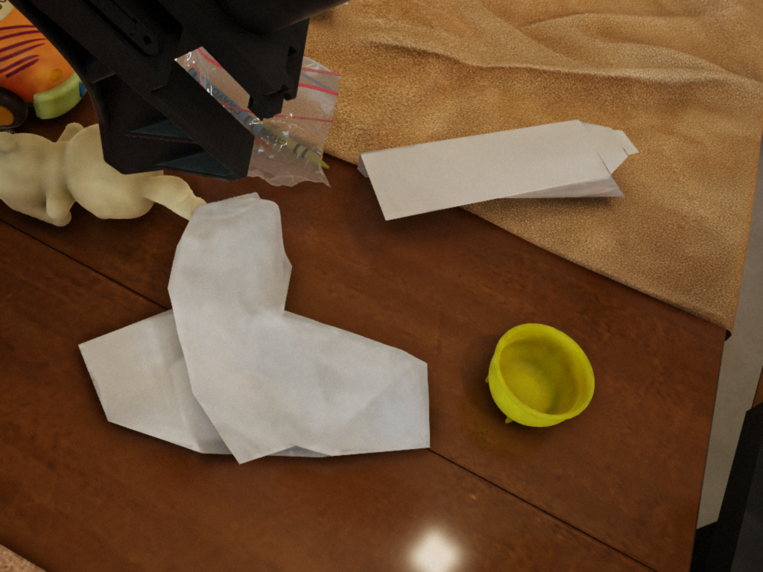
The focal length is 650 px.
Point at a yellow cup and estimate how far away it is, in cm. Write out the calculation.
Position in the image: (561, 385)
Edges: (517, 326), (560, 422)
Size in the image = √((560 − 517)² + (422 − 326)²) = 105 px
Actual size ≈ 6.0 cm
Depth = focal length × actual size / size in the image = 650 × 6.0 / 105 = 37.1 cm
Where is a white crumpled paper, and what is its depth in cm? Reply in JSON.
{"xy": [262, 366], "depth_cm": 35.4}
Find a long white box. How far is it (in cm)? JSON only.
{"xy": [515, 163], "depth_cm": 44.0}
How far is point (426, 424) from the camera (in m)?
0.356
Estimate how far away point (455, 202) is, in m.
0.416
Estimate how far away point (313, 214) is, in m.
0.439
